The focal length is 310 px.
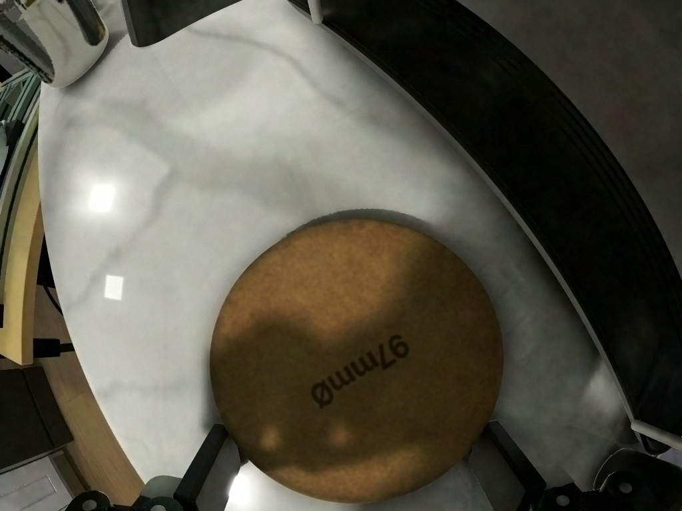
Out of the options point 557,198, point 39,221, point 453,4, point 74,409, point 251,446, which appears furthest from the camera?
point 74,409

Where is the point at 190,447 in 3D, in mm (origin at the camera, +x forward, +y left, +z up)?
(94, 58, -74)

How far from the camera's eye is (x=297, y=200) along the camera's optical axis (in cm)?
11.2

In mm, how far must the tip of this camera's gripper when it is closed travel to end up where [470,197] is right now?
100

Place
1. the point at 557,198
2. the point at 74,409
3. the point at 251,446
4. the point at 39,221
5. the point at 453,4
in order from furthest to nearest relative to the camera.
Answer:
the point at 74,409
the point at 39,221
the point at 453,4
the point at 557,198
the point at 251,446

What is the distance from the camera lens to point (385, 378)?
0.090m

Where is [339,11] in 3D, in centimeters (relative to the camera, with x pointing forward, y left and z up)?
(12.3, 0.1, 12.4)

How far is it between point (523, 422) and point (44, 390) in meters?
1.746

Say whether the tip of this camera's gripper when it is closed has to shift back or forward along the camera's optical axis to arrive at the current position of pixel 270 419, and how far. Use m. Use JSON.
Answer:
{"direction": "back", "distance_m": 0.019}

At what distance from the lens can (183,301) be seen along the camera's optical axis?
0.105 meters

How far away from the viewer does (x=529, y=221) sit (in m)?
0.098

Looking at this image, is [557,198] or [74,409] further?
[74,409]

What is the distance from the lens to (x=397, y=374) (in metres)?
0.091

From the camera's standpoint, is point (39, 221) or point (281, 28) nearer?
point (281, 28)

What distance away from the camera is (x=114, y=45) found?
5.19 inches

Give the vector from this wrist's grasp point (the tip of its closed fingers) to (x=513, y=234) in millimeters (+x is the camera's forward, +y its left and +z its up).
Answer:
(5, -63, 75)

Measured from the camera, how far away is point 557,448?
94 mm

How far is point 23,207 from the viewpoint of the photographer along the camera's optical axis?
0.301 meters

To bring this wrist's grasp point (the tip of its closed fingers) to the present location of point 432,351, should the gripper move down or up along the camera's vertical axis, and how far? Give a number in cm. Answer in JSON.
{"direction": "up", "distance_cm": 3.6}

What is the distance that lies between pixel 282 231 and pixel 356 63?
0.087 meters

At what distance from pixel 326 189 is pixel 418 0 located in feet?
0.412

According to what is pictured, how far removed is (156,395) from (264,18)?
0.625 ft

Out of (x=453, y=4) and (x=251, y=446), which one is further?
(x=453, y=4)

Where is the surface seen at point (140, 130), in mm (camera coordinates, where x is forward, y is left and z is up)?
(118, 95, 60)

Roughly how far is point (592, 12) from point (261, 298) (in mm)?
109

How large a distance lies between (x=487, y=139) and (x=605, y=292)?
0.085 m

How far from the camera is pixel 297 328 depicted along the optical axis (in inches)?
3.66
